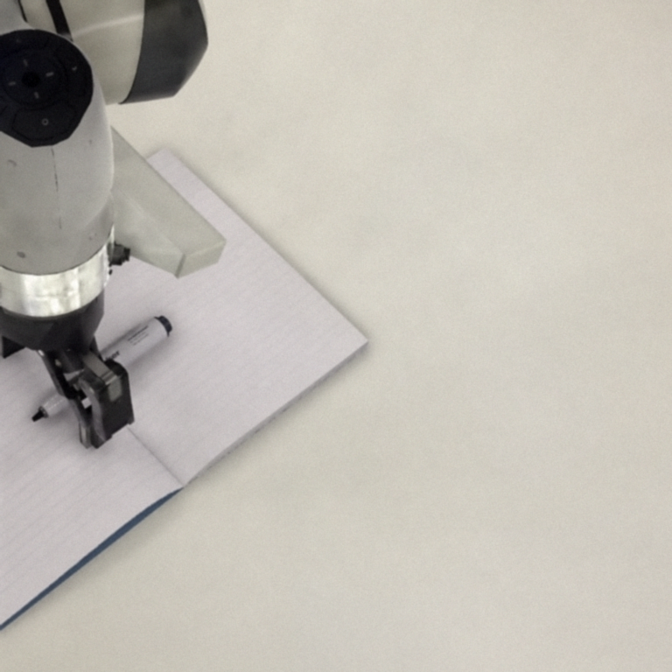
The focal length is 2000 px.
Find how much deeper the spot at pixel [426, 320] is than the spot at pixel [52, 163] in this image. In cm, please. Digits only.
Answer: 36
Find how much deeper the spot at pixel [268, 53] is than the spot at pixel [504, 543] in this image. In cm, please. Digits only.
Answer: 21
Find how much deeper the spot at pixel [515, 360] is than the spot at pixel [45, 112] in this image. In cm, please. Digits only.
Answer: 35
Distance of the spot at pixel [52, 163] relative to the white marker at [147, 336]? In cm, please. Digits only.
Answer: 31
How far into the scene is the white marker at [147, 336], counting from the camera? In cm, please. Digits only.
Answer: 140
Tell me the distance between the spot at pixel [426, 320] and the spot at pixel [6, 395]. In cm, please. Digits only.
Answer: 31
